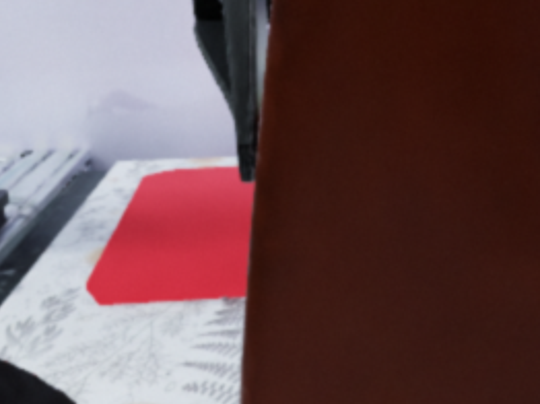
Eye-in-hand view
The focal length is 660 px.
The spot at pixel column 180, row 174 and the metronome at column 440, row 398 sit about 599 millimetres from each other.
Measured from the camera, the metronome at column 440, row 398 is 127 millimetres away.
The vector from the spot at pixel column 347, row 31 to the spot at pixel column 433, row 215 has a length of 34 millimetres.
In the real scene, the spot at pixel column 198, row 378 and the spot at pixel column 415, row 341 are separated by 263 millimetres, point to point.
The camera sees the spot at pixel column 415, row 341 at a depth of 123 millimetres.
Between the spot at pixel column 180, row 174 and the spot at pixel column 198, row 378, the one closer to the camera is the spot at pixel column 198, row 378.
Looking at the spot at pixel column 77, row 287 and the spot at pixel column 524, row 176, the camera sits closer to the spot at pixel column 524, row 176.
